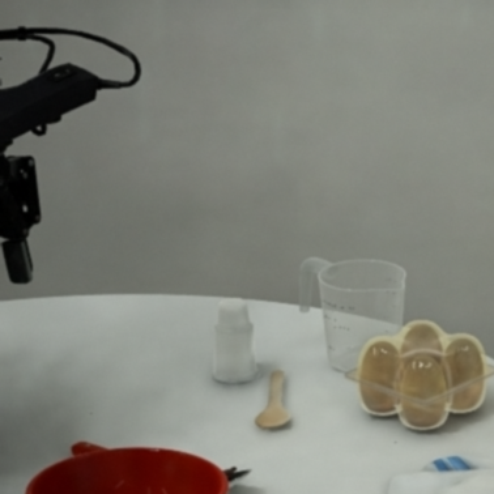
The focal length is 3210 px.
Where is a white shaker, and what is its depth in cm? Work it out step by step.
Pixel: (226, 367)
Edge pixels: (233, 324), (236, 385)
Span in the image = √((236 - 233)² + (385 - 324)²) = 61 px
True span ≈ 5.7 cm
Depth = focal length · true span / span in the image = 3210 · 5.7 / 61 = 300.0 cm
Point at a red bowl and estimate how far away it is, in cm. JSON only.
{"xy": [90, 476], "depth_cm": 263.4}
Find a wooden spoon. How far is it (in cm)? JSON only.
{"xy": [269, 421], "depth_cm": 283.4}
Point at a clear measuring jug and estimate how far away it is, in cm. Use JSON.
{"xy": [354, 297], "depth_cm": 289.8}
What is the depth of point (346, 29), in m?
3.167
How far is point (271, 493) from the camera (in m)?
2.700
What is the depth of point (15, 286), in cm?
338.3
